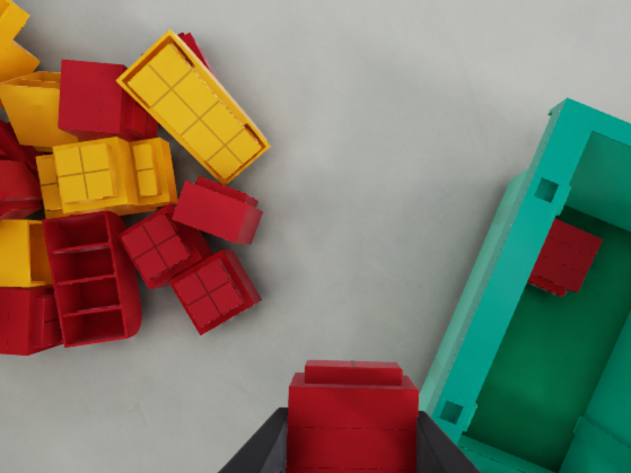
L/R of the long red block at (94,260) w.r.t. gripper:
Left
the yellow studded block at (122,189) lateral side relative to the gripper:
Left
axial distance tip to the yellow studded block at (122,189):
11 cm
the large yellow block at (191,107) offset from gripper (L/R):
Left 7 cm
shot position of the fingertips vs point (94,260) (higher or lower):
Lower
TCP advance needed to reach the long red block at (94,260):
12 cm
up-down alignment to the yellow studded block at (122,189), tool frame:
Up 4 cm
